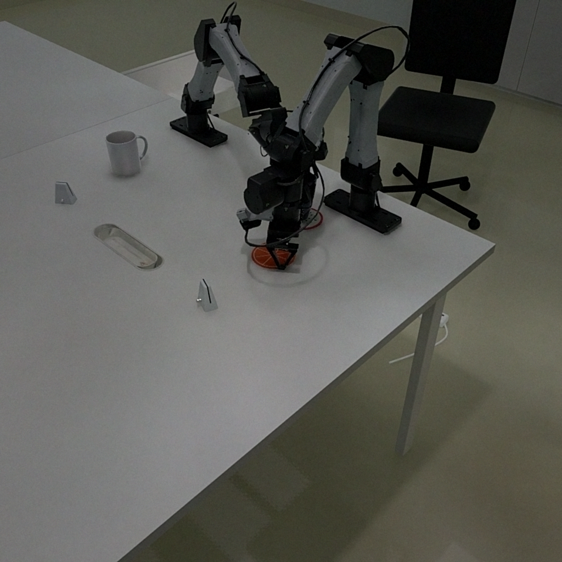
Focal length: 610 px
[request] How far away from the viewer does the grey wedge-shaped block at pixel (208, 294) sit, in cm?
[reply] 120cm
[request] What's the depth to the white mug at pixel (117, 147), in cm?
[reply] 158cm
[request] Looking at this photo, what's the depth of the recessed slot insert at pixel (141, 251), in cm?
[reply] 141cm
